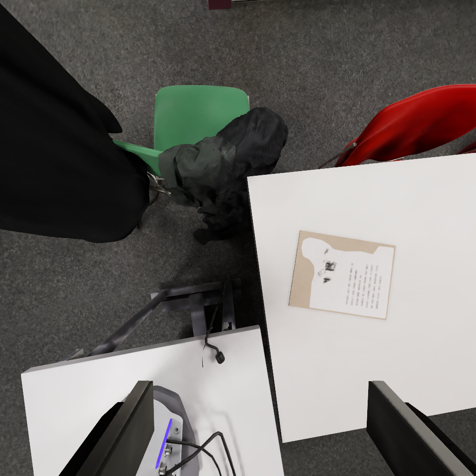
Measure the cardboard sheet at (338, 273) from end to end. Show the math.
Physical size ≈ 28.9 cm
Edges: (294, 267), (391, 282)
Apparent size = √((391 - 294)² + (282 - 267)²) = 98 px
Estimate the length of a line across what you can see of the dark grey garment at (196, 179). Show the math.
Physical size ≈ 19.1 cm
Edges: (166, 188), (232, 169)
Apparent size = √((232 - 166)² + (188 - 169)²) = 69 px
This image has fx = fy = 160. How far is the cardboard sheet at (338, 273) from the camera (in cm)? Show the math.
Distance = focal length · physical size / apparent size = 160 · 28.9 / 98 = 47.2 cm
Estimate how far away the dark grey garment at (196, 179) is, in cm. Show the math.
Distance = focal length · physical size / apparent size = 160 · 19.1 / 69 = 44.3 cm
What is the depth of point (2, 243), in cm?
112.4
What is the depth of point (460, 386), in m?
0.481
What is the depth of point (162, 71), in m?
1.209
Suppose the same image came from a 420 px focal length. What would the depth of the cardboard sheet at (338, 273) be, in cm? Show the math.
Distance = focal length · physical size / apparent size = 420 · 28.9 / 98 = 123.9 cm
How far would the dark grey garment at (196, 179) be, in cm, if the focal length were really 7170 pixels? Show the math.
Distance = focal length · physical size / apparent size = 7170 · 19.1 / 69 = 1984.7 cm
